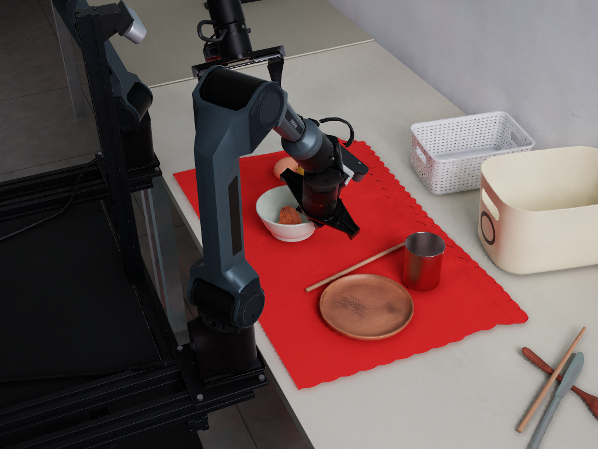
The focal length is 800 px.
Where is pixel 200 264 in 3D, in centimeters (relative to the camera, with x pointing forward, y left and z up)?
(107.7, 13.3, -5.4)

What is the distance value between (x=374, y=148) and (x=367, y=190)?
16.8 centimetres

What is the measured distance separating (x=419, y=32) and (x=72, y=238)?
37.98 inches

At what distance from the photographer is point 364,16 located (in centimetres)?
217.0

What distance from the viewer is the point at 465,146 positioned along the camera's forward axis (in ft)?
5.532

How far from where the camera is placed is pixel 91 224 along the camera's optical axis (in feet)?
5.017

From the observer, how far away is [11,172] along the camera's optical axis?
9.948 ft

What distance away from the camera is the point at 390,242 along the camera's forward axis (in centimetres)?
145.0

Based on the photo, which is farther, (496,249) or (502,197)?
(502,197)

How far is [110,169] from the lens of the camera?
49.22 inches

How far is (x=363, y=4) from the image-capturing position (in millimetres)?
2155

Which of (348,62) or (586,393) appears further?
(348,62)

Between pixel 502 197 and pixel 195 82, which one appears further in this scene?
pixel 195 82

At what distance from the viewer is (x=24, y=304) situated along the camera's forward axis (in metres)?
1.353

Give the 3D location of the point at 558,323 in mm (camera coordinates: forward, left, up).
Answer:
(1286, -418, -158)

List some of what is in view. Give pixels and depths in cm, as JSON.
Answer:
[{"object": "reddish-brown wooden spoon", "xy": [529, 355], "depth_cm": 121.4}, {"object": "metal cup", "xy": [424, 275], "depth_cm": 131.4}, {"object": "knife", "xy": [572, 375], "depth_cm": 118.5}, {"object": "white basket", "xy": [431, 171], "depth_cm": 154.8}, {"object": "brown wooden plate", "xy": [358, 301], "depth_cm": 131.7}]

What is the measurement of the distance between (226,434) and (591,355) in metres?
1.086

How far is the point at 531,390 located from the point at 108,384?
62.4 cm
